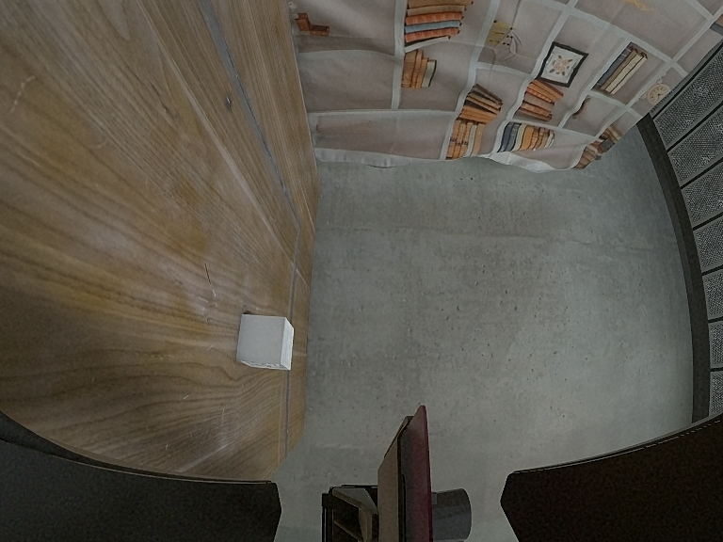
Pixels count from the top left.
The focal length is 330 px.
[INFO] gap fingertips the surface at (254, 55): 17 inches.
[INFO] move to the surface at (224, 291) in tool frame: 6 inches to the left, then 0 inches up, then 10 inches forward.
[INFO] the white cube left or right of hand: Left.
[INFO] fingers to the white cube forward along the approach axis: 11 inches.
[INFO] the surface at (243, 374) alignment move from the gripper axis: 6 inches to the left, then 4 inches down.
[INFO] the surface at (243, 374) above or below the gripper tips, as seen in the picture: Above.
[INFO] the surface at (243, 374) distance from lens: 14 inches.
